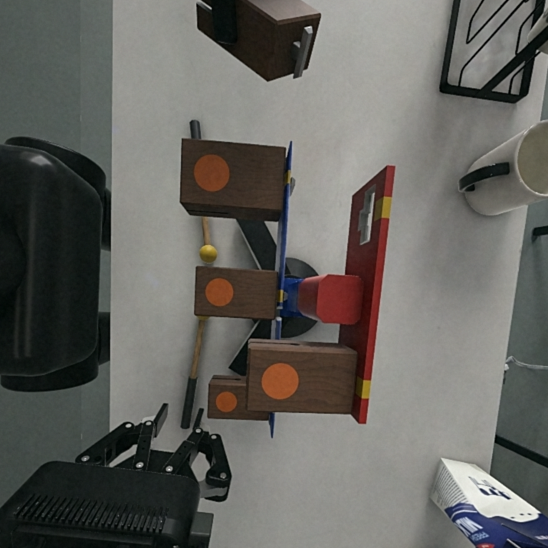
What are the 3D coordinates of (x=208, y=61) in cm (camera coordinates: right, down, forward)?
(-9.1, -26.4, 39.2)

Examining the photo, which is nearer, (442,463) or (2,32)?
(442,463)

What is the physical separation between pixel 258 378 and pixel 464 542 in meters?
0.551

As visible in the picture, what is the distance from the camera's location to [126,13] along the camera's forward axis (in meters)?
0.386

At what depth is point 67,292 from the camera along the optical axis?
300mm

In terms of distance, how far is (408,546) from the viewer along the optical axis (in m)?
0.342

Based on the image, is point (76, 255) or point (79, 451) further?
point (79, 451)

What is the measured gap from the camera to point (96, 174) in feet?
1.374

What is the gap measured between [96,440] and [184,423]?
105.5 cm

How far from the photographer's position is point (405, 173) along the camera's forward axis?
410mm

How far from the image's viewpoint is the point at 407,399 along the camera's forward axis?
371 mm

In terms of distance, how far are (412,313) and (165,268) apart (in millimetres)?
369

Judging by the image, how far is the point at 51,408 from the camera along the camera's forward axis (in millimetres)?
940

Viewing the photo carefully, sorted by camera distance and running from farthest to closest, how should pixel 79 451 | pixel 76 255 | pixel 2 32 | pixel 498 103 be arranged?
pixel 2 32 → pixel 79 451 → pixel 498 103 → pixel 76 255

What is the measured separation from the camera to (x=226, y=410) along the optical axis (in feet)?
0.714

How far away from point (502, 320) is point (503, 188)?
0.640 feet

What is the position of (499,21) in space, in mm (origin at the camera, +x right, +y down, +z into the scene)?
(310, -335, 450)
